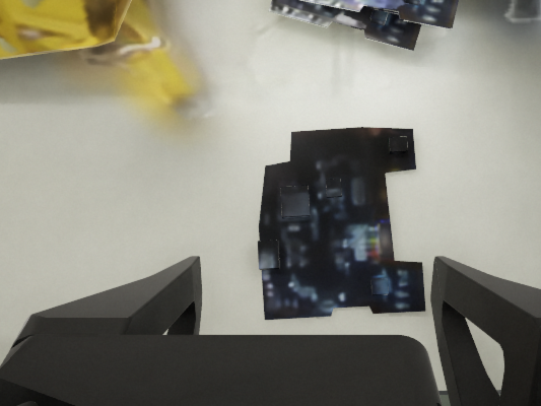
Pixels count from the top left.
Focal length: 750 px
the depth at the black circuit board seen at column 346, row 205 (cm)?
Maybe 23.8 centimetres.
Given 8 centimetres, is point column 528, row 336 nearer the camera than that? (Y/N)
N.
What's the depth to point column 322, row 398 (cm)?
Depth: 11.3 centimetres.
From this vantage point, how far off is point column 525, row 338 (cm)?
Roughly 13.3 centimetres from the viewpoint.
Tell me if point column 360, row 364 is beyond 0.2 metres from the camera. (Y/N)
N.
